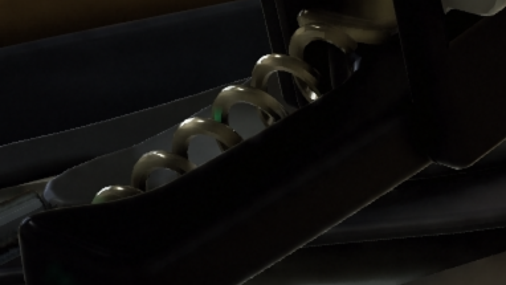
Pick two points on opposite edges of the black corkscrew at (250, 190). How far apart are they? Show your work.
True size ≈ 2.3 cm
Edge pixels: (202, 118), (292, 252)
Apparent size = √((292 − 202)² + (252 − 118)²) = 161 px
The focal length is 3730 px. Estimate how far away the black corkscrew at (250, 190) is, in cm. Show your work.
Distance from the camera = focal length × true size / apparent size = 3730 × 2.3 / 161 = 53.3 cm
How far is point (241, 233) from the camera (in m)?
0.510
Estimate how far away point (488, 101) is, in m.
0.533
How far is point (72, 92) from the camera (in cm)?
97.6
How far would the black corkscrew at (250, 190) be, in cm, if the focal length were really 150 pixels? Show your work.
Distance from the camera = focal length × true size / apparent size = 150 × 2.3 / 161 = 2.1 cm
